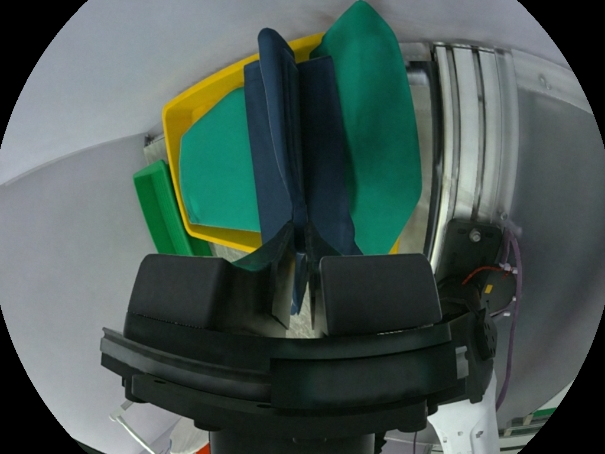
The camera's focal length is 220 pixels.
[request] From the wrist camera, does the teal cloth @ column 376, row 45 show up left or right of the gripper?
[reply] right
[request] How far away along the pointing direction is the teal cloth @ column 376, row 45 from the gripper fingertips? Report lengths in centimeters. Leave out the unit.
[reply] 8.3
